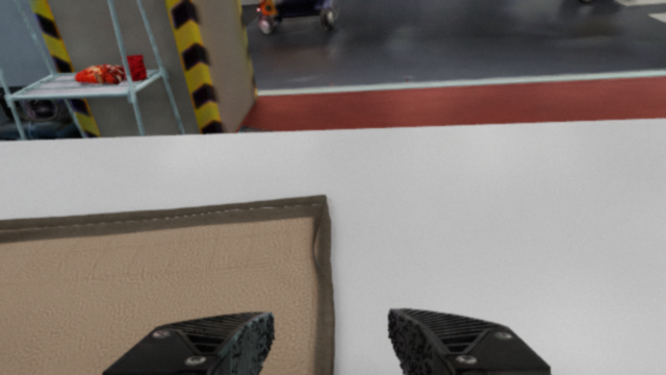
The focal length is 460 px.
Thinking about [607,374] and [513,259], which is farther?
[513,259]

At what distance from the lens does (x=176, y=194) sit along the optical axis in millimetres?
428

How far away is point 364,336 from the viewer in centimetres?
27.0

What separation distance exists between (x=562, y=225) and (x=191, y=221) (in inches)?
11.46

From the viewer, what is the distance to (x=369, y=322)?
10.98 inches

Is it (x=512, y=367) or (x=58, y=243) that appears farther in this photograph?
(x=58, y=243)

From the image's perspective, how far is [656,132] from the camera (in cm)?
45.0

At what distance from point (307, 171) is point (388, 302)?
187mm

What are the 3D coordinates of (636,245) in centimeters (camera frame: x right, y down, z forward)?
(21.1, 4.0, 31.7)

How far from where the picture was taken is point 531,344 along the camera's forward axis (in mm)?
256

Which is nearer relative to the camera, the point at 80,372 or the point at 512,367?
the point at 512,367

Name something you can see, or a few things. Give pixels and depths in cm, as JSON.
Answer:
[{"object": "rack", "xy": [119, 90], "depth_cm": 185.7}]

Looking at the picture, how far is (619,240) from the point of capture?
322 mm

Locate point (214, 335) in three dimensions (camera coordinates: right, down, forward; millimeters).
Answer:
(-34, 43, 133)

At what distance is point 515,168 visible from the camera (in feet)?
1.365

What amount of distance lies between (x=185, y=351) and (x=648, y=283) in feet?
0.951

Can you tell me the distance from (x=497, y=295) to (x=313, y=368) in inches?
4.93

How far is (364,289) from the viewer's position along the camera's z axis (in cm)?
30.3
